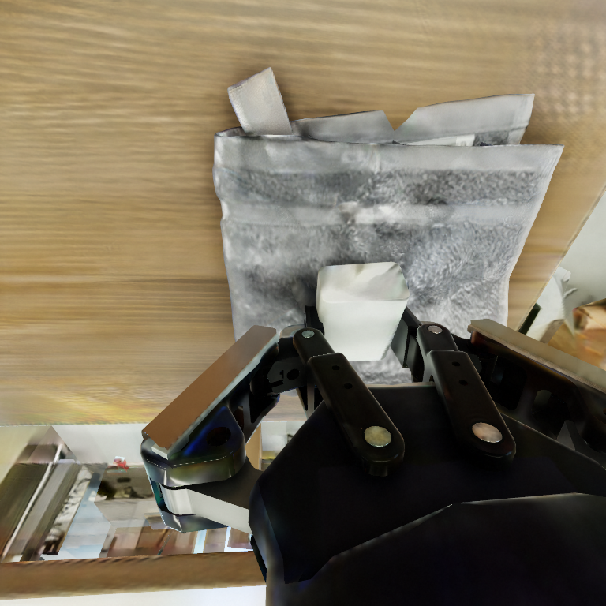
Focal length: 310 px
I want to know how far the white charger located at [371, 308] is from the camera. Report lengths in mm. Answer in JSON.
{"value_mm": 130}
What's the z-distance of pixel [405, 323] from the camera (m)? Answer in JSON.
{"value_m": 0.136}
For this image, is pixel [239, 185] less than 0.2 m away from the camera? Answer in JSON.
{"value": true}
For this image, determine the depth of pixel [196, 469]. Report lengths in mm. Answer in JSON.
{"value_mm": 71}
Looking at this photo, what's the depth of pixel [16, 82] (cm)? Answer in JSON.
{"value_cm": 13.4}
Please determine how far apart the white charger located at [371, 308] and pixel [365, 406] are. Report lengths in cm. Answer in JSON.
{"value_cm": 5.8}
